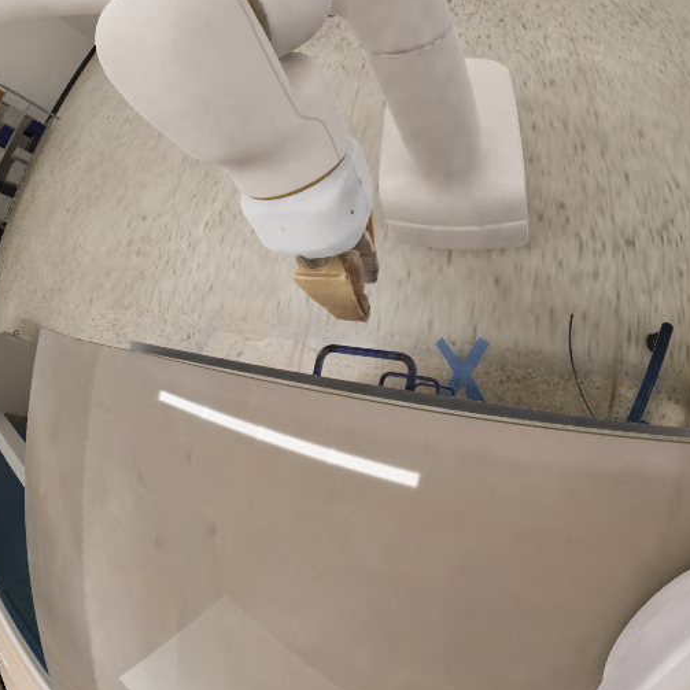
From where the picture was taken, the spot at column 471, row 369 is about 954 mm away.
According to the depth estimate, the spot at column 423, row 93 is 491 mm from the camera.
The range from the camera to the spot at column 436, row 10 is 351 mm.
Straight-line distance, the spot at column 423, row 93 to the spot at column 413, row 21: 141 mm.
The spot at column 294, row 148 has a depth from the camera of 176 mm.
